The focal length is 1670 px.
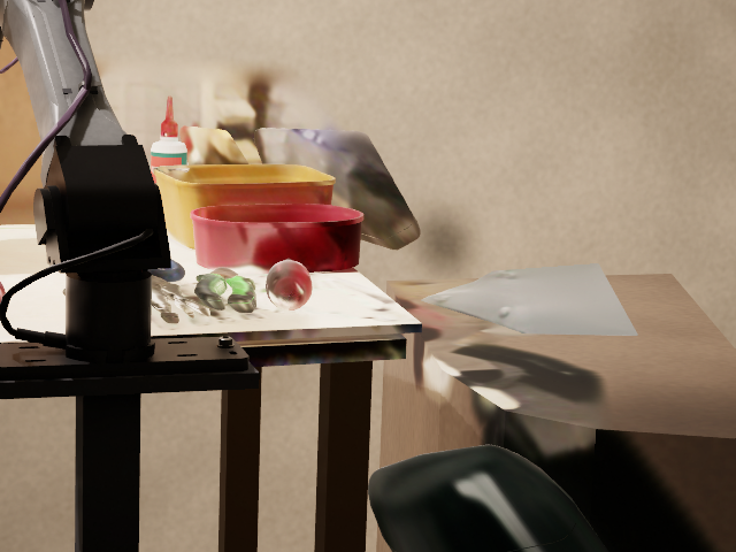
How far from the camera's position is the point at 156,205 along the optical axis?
1210 millimetres

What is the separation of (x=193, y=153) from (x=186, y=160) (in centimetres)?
2.4

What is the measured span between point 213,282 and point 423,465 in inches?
10.84

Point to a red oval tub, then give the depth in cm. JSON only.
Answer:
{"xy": [286, 228], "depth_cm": 165.8}

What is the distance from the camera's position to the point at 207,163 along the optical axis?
194.4cm

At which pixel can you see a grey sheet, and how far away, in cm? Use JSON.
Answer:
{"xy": [505, 292], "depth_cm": 171.7}

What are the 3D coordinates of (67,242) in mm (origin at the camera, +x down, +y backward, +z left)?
(-24, -1185, 214)

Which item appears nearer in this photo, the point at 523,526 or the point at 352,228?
the point at 523,526

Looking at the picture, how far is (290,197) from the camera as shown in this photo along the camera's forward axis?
1.784 metres

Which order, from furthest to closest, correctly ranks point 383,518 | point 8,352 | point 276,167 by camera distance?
point 276,167, point 383,518, point 8,352

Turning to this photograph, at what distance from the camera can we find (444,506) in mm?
1415

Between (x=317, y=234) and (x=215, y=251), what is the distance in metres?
0.104

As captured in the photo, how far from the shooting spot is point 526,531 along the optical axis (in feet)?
4.684

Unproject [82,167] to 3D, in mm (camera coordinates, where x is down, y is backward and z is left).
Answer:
(-78, -1202, 206)

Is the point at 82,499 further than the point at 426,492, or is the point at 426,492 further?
the point at 426,492

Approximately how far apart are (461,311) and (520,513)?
31.5 cm

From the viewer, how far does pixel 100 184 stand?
1.197 meters

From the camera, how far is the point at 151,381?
1199 millimetres

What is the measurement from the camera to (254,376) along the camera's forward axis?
1.221 m
